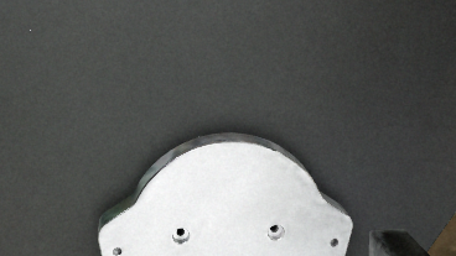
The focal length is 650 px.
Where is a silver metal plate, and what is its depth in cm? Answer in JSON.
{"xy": [181, 225], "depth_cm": 47.4}
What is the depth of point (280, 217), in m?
0.485
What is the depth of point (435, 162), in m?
0.518
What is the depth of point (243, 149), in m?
0.470
